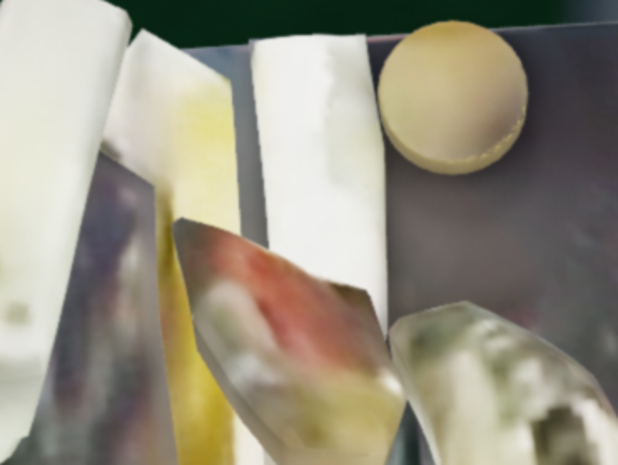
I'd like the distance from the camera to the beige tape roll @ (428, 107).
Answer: about 629 mm
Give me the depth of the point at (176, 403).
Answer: about 635 mm
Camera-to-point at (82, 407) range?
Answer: about 639 mm
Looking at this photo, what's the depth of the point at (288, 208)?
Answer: about 631 mm
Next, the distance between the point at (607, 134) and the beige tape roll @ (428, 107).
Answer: about 75 mm
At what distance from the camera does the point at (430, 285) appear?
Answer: about 636 mm
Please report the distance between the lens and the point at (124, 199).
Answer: about 654 mm
